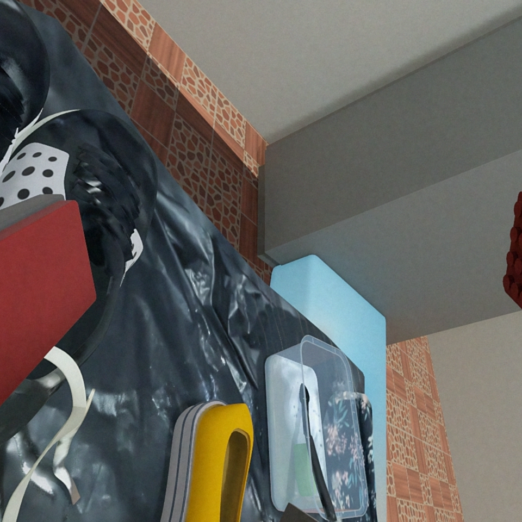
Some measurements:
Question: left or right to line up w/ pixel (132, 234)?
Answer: Aligning the TCP with pixel (132, 234) requires a shift to the left.

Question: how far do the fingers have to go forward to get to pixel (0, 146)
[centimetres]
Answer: Only counting the approach direction, pixel (0, 146) is forward of the fingertip plane by 15.8 cm.

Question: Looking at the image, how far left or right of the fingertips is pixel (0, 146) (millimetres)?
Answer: The lateral shift required before the jaws line up with pixel (0, 146) is 160 mm left.

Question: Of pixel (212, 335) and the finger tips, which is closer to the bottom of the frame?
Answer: Pixel (212, 335) is closer to the bottom edge than the finger tips.

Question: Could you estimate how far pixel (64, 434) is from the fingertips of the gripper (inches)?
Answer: The straight-line distance between the gripper tips and pixel (64, 434) is 9.0 in.

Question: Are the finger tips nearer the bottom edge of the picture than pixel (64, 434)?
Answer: No.

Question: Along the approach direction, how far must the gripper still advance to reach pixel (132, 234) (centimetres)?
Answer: Pixel (132, 234) lies ahead of the gripper tips, along the gripper axis, by 23.3 cm.

